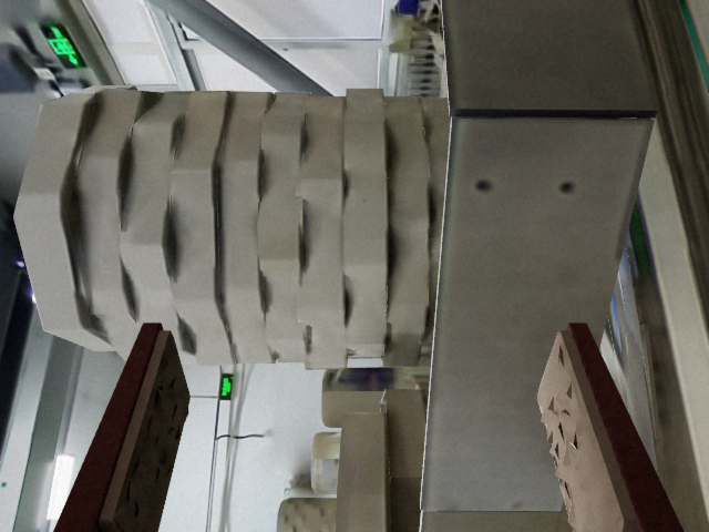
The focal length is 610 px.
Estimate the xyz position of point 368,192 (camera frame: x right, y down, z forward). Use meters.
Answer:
(0.016, -0.084, 0.699)

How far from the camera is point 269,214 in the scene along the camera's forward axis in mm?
686

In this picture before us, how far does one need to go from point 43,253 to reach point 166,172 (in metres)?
0.154

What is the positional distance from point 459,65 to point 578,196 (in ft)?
0.155

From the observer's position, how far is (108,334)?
2.406 ft

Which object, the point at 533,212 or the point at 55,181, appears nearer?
the point at 533,212

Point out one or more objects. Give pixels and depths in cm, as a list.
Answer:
- stacked cardboard tray [65, 145]: 66.0 cm

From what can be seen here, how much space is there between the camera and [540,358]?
19.0 centimetres

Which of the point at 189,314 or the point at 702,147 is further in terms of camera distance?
the point at 189,314

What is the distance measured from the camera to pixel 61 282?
2.173 feet

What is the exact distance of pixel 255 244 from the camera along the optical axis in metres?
0.697

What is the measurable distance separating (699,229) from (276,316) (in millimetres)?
453

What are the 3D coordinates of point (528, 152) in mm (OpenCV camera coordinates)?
(45, -29, 158)

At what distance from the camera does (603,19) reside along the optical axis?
16.6 centimetres

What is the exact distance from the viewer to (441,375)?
0.193 m

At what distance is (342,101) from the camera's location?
30.27 inches

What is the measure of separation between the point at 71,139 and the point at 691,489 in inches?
26.77

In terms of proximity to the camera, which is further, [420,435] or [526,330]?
[420,435]
